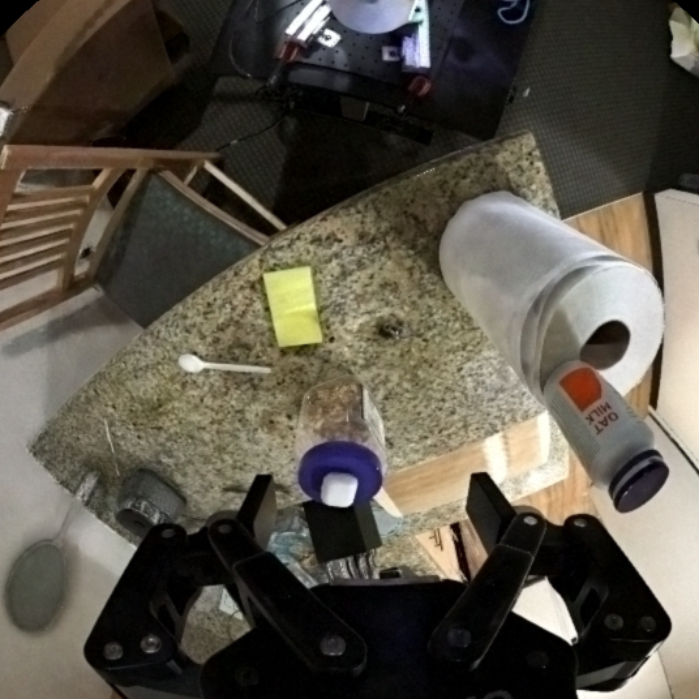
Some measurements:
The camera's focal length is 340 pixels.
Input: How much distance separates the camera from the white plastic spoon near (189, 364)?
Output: 0.521 metres
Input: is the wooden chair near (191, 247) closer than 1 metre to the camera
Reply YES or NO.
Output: YES
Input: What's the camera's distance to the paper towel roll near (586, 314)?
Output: 0.188 metres
